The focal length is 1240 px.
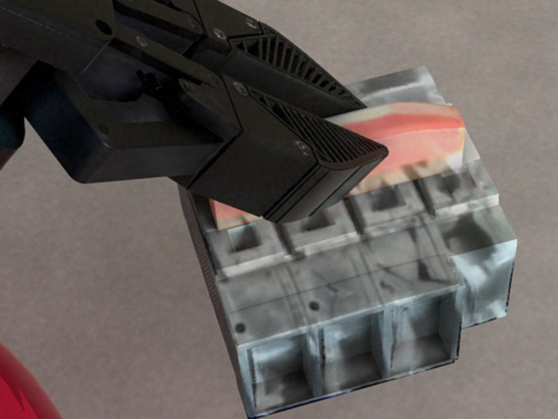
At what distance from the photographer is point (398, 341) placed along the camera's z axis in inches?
17.51

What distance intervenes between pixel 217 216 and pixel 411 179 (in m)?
0.069

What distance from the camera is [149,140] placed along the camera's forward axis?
1.050ft

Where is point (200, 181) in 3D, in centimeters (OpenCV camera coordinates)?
(-2.3, -0.8, 35.6)

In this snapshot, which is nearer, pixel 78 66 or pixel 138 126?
pixel 78 66

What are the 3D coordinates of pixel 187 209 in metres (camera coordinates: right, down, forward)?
(-0.033, 0.000, 0.456)

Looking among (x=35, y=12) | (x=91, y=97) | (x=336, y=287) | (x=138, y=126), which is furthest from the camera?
(x=336, y=287)

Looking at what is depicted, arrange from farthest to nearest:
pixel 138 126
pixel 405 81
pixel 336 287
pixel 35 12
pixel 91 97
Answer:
pixel 405 81 > pixel 336 287 > pixel 91 97 > pixel 138 126 > pixel 35 12

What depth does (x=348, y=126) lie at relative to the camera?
1.334ft

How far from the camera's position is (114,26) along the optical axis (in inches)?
11.99

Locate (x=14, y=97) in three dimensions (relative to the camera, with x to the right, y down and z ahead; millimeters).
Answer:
(-67, -28, 315)

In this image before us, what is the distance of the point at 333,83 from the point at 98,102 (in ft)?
0.369

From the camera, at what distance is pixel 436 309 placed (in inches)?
17.16

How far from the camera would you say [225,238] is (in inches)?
16.37

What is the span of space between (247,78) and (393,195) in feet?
0.239

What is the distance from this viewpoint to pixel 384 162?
1.359ft

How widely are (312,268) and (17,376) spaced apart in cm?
10.4

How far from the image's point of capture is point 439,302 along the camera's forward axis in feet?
1.421

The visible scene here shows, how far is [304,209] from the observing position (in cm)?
38.4

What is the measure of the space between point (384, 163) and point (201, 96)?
0.093 meters

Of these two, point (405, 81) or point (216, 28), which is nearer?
point (216, 28)

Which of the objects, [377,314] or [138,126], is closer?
[138,126]

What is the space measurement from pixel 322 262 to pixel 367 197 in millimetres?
28
